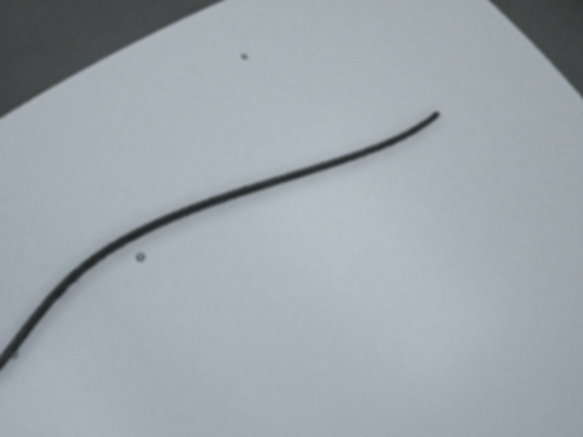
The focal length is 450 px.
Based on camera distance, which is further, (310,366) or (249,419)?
(310,366)

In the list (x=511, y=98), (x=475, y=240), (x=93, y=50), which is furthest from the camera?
(x=93, y=50)

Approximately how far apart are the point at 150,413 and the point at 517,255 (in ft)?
0.943

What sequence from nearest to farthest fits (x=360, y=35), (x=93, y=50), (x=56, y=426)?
(x=56, y=426), (x=360, y=35), (x=93, y=50)

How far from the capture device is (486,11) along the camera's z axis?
1.475 ft

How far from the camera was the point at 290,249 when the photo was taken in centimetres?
27.4

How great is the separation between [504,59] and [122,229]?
410 millimetres

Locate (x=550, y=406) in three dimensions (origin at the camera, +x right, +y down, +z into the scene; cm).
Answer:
(20.1, 15.1, 29.1)

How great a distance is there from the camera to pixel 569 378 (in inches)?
12.02

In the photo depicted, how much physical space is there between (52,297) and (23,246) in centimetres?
3.7

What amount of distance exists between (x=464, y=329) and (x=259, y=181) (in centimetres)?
17.3

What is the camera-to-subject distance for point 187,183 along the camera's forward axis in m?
0.268

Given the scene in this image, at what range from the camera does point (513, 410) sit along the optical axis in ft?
0.922

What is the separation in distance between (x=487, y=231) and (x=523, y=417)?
147 millimetres

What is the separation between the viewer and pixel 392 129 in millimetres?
334

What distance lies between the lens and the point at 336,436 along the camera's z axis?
0.242m

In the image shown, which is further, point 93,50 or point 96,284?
point 93,50

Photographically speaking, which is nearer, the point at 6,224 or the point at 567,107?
the point at 6,224

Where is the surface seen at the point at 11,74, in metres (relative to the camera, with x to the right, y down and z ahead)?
(-0.757, -0.372, 1.005)

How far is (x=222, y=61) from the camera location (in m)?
0.308

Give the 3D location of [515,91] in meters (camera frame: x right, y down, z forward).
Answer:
(0.231, -0.124, 0.408)

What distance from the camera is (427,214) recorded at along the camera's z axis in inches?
12.41

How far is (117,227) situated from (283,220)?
0.101 metres
